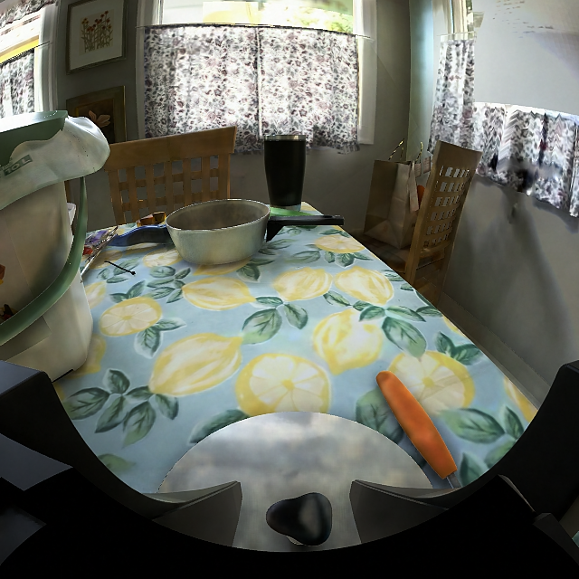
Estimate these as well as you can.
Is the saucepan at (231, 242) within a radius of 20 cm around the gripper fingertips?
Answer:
no
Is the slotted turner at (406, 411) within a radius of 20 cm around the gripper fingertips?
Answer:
yes
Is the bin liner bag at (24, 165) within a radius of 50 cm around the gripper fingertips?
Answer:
yes
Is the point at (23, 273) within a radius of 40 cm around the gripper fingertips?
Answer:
yes
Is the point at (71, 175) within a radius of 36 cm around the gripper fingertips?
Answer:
yes
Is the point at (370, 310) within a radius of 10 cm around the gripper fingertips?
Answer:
no
